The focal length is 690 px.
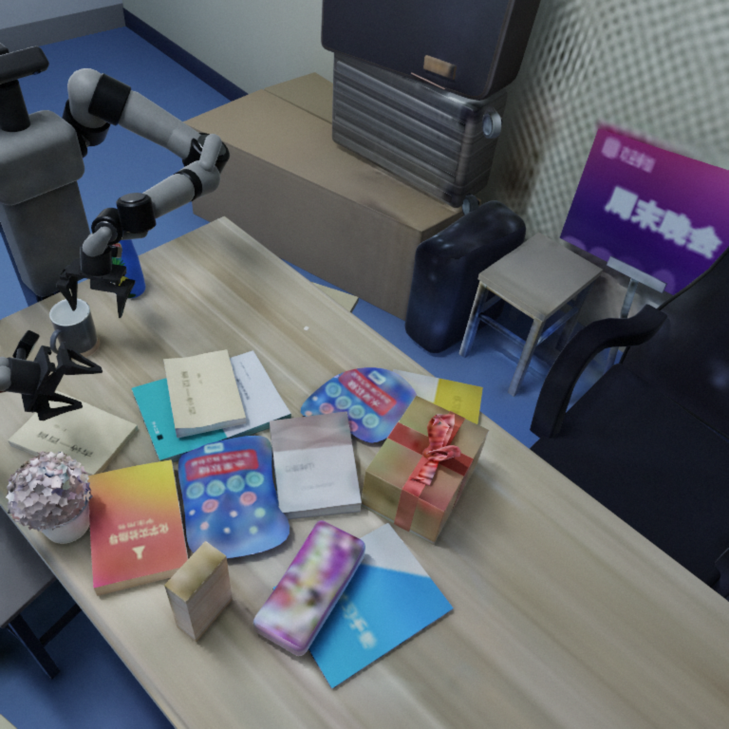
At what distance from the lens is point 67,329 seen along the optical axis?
142.9 cm

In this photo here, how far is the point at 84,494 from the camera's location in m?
1.20

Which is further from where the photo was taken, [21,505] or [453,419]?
[453,419]

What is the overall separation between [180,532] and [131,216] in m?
0.58

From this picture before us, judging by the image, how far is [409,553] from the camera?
124.8 cm

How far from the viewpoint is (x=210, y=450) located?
1.34 metres

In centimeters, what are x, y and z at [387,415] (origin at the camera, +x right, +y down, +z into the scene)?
(4.8, 10.6, 144.1)

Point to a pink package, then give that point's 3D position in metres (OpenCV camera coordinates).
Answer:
(313, 596), at (-0.083, 0.379, 1.131)

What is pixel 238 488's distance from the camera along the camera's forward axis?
128.4 centimetres

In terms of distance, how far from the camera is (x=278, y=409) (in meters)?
1.43

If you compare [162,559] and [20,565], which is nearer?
[162,559]

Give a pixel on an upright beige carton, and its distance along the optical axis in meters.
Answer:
(198, 605), 1.053 meters

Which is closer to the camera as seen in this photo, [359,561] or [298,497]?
[359,561]

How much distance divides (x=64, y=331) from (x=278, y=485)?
1.848ft

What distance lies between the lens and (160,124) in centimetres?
146.0

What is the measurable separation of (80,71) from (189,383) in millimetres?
667

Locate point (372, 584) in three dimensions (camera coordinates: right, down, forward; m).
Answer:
(0.014, 0.382, 1.204)

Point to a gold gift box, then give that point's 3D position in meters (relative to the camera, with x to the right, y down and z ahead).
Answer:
[414, 473], at (0.088, 0.193, 1.229)

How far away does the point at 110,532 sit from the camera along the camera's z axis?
1205 millimetres

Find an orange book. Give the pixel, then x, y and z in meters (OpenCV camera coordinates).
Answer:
(131, 524), at (-0.410, 0.282, 1.219)

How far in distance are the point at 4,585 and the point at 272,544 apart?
67.1 cm
